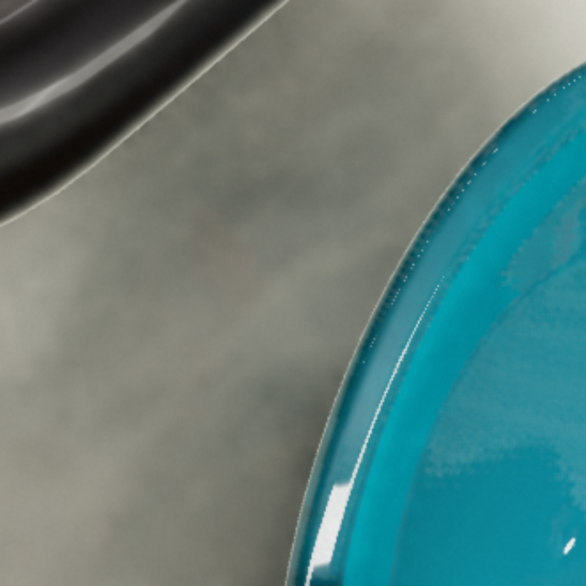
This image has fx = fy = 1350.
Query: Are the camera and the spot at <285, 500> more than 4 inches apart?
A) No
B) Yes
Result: B
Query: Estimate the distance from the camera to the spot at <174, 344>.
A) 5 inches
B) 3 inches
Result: A
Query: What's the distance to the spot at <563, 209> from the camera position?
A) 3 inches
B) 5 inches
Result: B
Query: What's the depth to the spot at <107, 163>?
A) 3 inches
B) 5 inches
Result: B
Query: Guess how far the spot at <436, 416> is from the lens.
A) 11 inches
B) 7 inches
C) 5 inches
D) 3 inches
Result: C
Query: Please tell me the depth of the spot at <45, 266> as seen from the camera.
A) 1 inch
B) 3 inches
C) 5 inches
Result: C
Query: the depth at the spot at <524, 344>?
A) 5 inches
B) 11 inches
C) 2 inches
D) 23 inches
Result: A
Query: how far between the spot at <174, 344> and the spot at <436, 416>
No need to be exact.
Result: 1 inch
